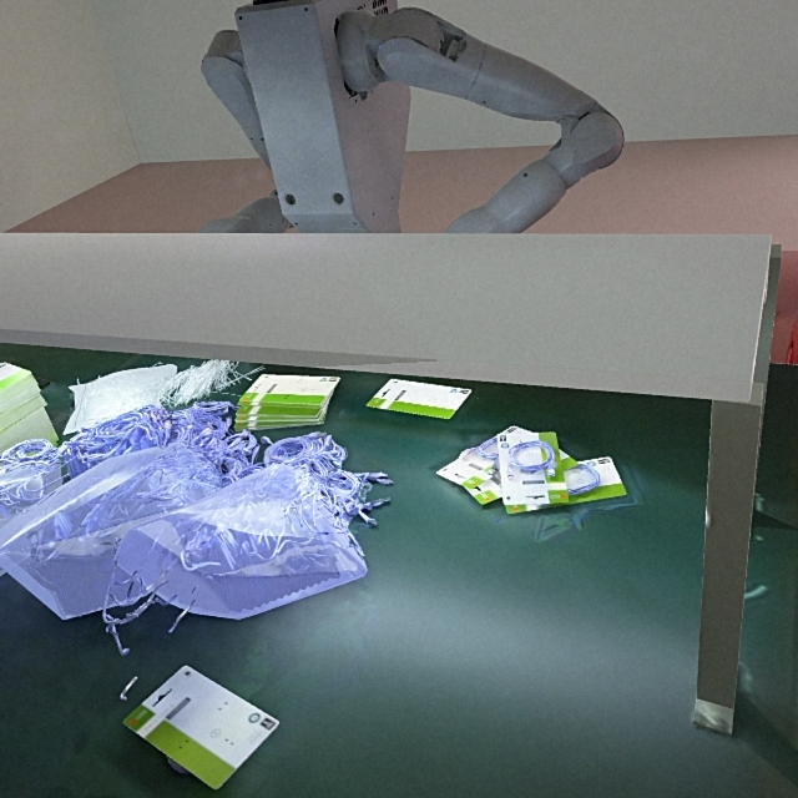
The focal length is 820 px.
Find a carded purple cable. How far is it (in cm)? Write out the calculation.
Location: (551, 480)
Edge pixels: (500, 471), (562, 465)
Size in pixels = √((562 - 500)² + (471 - 465)²) = 62 px
Physical size ≈ 10.0 cm
Distance from the camera = focal length × physical size / size in pixels = 820 × 10.0 / 62 = 132.3 cm
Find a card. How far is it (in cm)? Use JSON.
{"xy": [317, 390], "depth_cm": 164.3}
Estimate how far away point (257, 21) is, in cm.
160.2
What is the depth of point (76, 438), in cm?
145.9
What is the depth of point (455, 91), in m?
1.658
